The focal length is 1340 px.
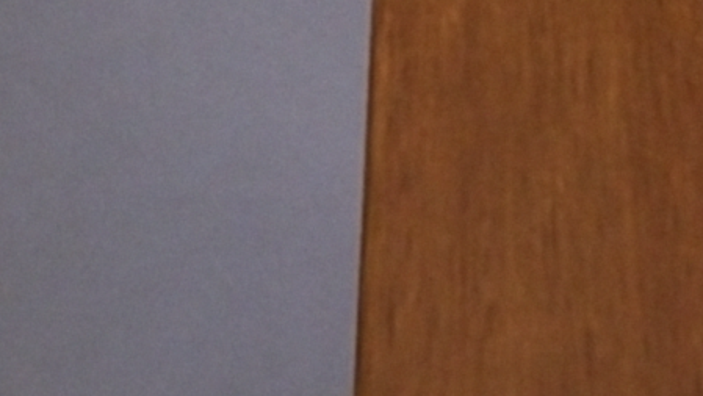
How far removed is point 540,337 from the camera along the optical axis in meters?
0.067

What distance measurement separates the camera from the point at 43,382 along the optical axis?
0.261m

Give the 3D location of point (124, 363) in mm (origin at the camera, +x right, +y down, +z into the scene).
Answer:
(-44, 32, 266)

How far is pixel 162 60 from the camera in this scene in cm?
30.5

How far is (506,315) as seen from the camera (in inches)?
2.68

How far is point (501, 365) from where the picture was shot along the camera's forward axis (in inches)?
2.63

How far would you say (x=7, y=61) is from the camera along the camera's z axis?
0.297 m

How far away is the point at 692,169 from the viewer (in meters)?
0.071

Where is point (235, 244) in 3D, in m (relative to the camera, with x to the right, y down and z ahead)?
(-0.024, 0.010, 0.285)

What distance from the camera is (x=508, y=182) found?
0.072 metres

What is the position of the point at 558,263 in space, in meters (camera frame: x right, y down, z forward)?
(0.011, 0.003, 0.069)

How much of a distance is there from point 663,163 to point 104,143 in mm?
230

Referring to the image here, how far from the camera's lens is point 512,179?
7.2cm
